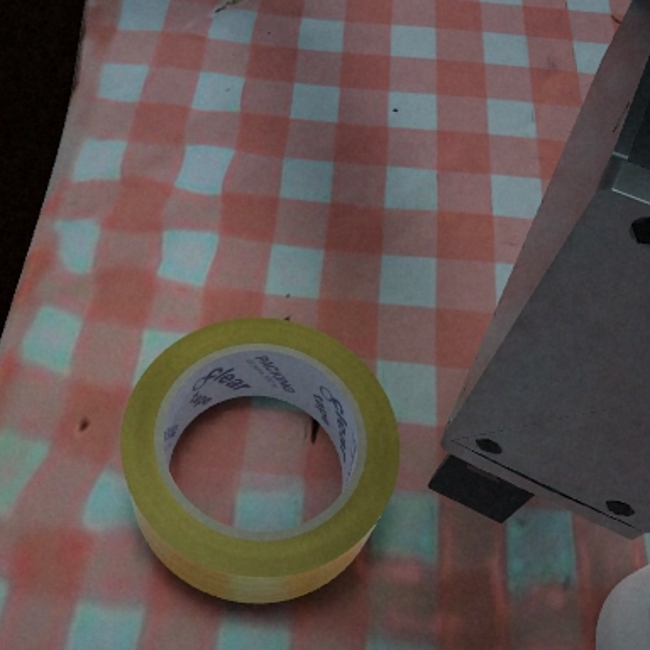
Does the large yellow tape roll at <276, 564> measure less than 210 mm from side to side?
Answer: Yes
Looking at this photo, what's the depth of the large yellow tape roll at <276, 564>?
Answer: 277 mm
